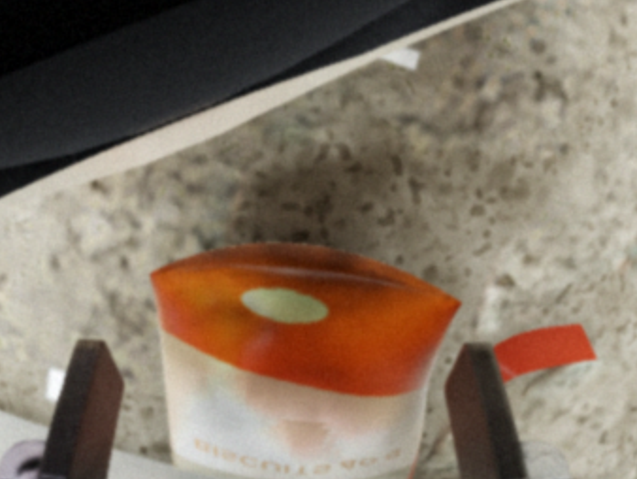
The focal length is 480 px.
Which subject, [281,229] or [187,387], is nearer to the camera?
[187,387]

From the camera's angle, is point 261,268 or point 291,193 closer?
point 261,268

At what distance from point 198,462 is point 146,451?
36mm

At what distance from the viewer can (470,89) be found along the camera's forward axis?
163 mm

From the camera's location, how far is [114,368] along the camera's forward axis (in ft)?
0.356

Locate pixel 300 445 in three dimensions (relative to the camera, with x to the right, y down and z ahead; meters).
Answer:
(-0.005, 0.060, 0.130)

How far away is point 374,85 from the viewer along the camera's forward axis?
160mm

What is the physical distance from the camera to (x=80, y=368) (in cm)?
9.6

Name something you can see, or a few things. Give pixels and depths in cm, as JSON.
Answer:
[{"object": "red strip", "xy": [519, 361], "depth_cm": 16.9}]

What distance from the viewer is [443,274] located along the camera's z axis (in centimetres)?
17.1

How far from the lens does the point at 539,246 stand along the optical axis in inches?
6.80

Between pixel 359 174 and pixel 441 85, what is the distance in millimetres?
45

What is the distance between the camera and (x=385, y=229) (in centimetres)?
16.8

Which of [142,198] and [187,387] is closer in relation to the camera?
[187,387]

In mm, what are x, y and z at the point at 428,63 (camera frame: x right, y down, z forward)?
(40, -63, 160)

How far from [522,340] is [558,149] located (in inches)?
2.96

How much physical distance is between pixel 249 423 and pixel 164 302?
0.139 ft

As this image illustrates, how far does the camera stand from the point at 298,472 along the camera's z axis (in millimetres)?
138
